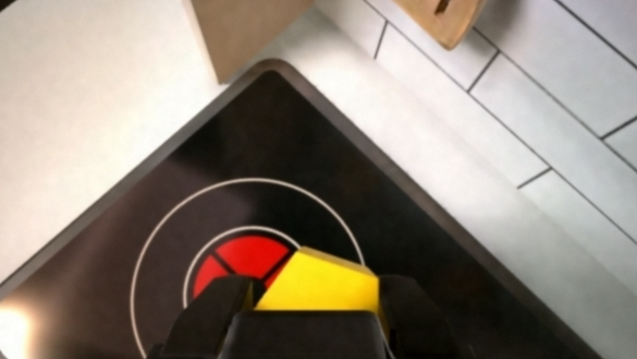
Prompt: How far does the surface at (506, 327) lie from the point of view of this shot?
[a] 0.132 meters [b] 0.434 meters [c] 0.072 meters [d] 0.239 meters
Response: [d]

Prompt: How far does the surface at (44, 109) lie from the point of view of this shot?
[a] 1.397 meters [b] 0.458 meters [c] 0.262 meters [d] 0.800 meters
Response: [c]

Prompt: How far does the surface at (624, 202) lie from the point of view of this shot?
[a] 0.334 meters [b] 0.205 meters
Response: [b]

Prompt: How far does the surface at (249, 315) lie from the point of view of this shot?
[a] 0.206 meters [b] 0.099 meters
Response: [b]

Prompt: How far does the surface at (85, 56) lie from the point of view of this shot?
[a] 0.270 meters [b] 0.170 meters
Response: [a]

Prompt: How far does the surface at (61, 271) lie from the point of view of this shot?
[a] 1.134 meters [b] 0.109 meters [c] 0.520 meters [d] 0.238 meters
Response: [d]

